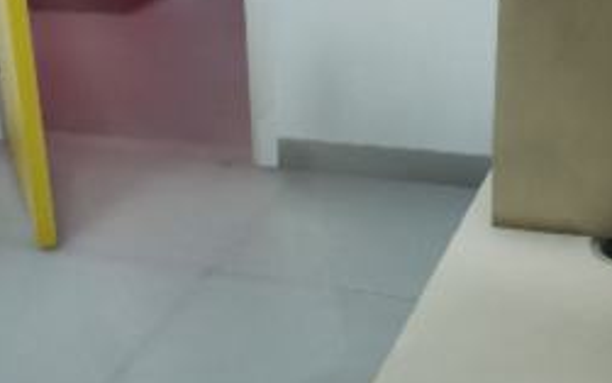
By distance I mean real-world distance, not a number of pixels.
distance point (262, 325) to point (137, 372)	0.27 m
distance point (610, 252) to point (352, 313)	1.40 m
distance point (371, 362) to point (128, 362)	0.45 m
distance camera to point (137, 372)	1.96 m
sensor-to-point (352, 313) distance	2.13 m
